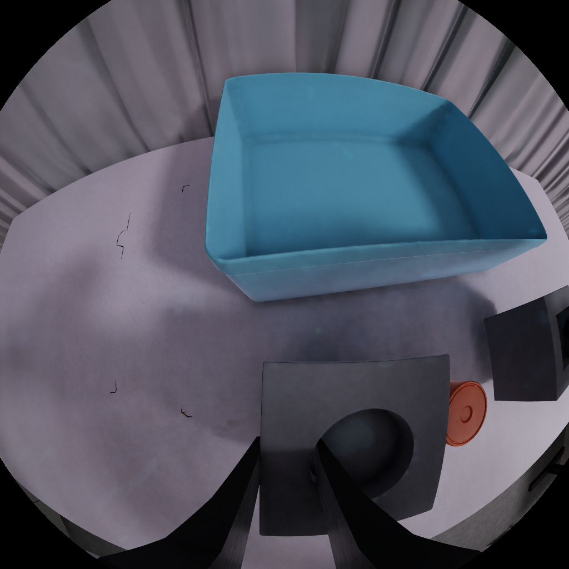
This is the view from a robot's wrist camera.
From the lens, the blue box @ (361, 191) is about 24.7 centimetres away.
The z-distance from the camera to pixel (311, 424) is 8.0 centimetres.
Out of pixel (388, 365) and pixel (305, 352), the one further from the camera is pixel (305, 352).
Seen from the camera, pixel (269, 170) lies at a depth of 25.7 centimetres.
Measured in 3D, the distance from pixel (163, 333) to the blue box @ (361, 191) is 26.6 centimetres.
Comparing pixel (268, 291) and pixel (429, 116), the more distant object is pixel (429, 116).
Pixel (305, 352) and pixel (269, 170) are 21.2 centimetres apart.
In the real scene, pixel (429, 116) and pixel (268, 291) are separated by 36.3 centimetres, point to point.
